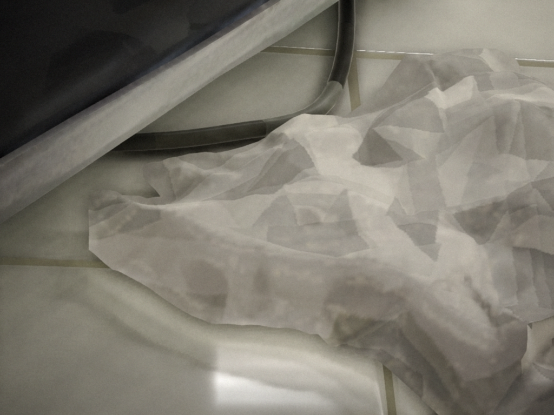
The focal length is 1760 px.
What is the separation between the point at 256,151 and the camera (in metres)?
0.532

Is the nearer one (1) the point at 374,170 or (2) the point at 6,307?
(2) the point at 6,307

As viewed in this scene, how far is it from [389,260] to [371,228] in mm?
17

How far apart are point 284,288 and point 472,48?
0.160m

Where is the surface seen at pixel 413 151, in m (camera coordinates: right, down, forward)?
(0.041, -0.017, 0.525)

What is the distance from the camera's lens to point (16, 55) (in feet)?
1.475

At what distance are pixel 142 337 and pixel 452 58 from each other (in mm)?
157

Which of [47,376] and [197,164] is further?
[197,164]

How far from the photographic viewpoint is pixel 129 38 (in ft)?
1.596

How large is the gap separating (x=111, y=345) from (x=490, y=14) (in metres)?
0.214

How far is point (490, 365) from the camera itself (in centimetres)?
46.0

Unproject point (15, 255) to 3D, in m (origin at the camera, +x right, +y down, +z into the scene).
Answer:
(-0.075, 0.014, 0.503)

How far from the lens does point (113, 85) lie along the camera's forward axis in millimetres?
493

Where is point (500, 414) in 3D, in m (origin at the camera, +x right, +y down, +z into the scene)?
(0.057, 0.053, 0.454)

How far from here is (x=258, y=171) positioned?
51.2 cm

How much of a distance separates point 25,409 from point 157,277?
0.054m

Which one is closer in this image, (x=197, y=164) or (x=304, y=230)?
(x=304, y=230)

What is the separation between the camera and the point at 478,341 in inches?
18.20

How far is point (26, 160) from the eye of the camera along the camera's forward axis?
1.549ft

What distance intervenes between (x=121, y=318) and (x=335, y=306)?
0.197 ft

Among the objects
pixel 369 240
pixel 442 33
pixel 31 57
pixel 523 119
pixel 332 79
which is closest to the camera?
pixel 31 57

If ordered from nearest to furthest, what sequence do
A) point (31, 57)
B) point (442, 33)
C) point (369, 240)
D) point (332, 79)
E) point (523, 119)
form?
point (31, 57) → point (369, 240) → point (523, 119) → point (332, 79) → point (442, 33)

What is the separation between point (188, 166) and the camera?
0.522m
